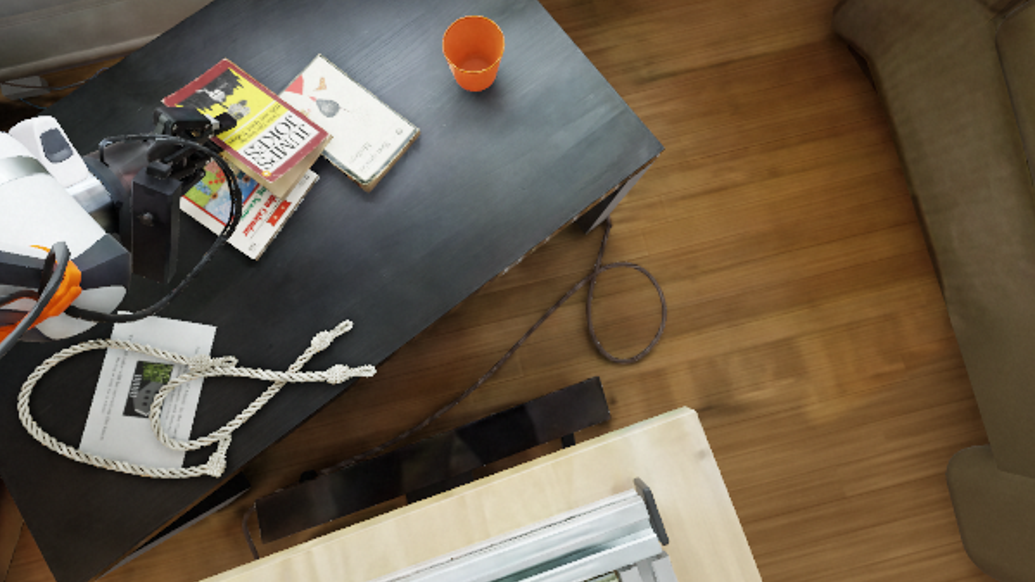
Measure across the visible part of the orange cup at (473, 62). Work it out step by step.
Actual size ~ 9.5 cm
Edge pixels: (473, 15), (473, 91)
Apparent size = 91 - 15 = 76 px
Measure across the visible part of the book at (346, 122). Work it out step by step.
Actual size ~ 18.1 cm
Edge pixels: (293, 79), (395, 163)
Apparent size = sqrt((395 - 293)**2 + (163 - 79)**2) = 132 px
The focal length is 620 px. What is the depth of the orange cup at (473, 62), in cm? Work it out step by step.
Distance from the camera = focal length * actual size / apparent size = 620 * 9.5 / 76 = 77.5 cm
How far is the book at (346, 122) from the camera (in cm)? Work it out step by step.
Distance from the camera = focal length * actual size / apparent size = 620 * 18.1 / 132 = 85.0 cm
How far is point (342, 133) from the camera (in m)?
0.808
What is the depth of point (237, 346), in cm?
76.9
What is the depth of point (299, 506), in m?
1.076
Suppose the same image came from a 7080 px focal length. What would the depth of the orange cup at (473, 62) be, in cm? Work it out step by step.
Distance from the camera = focal length * actual size / apparent size = 7080 * 9.5 / 76 = 885.0 cm
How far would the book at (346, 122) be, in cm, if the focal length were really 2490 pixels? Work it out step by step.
Distance from the camera = focal length * actual size / apparent size = 2490 * 18.1 / 132 = 341.4 cm
